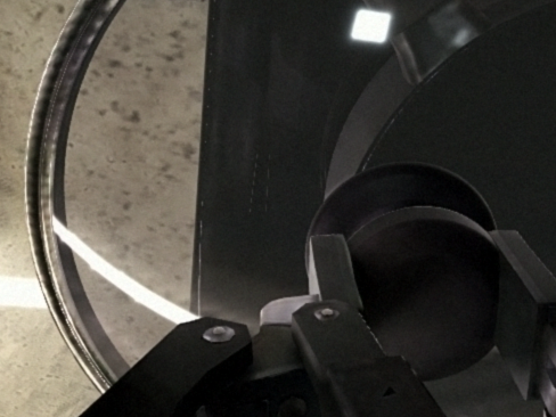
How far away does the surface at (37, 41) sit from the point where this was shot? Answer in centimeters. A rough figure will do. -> about 37 cm
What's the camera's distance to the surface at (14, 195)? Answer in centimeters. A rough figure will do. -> about 40 cm
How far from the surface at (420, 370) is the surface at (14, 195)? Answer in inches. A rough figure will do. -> about 12 in
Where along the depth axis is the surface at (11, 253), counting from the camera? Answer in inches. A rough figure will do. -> about 16 in
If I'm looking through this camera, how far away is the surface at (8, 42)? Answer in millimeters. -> about 375 mm
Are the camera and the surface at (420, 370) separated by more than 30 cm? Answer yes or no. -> no
